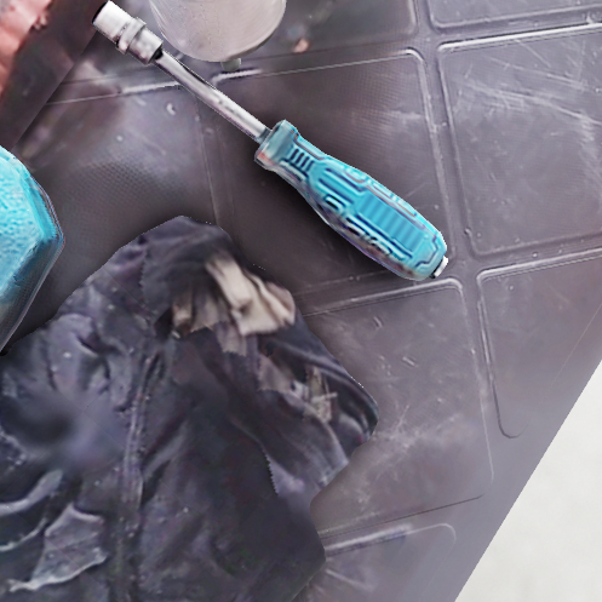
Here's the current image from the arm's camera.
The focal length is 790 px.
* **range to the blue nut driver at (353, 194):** 12.3 in
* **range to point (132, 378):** 11.9 in
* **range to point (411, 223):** 12.5 in
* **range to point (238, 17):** 9.6 in
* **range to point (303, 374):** 12.7 in
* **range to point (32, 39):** 11.4 in
